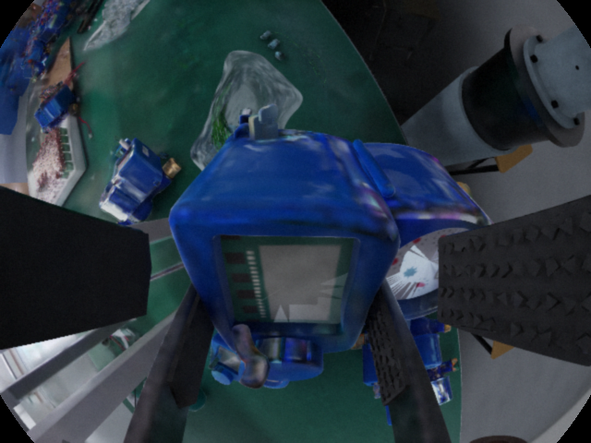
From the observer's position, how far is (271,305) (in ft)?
0.314

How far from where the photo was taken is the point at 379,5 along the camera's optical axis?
32.34 inches

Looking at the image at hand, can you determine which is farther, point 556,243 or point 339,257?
point 339,257

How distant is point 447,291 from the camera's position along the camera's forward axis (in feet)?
0.172

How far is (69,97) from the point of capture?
41.2 centimetres

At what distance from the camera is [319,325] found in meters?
0.102

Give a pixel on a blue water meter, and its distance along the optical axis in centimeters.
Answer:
(136,203), 35.9 centimeters

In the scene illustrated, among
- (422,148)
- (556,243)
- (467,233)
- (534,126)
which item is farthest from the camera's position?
(422,148)

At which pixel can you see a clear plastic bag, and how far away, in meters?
[108,29], 0.343 meters

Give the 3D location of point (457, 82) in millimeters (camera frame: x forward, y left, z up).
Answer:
(302, -291, 249)

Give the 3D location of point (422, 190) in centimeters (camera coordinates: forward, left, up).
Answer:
(8.1, -4.9, 1.2)

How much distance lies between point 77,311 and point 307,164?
0.081 metres

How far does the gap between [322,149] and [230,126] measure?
355 mm

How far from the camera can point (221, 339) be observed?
0.336 metres

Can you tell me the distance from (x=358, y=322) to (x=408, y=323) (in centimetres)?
27.1

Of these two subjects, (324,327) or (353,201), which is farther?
(324,327)

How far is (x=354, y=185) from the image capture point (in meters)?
0.074

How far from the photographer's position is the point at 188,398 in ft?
0.205

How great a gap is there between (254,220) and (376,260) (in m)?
0.038
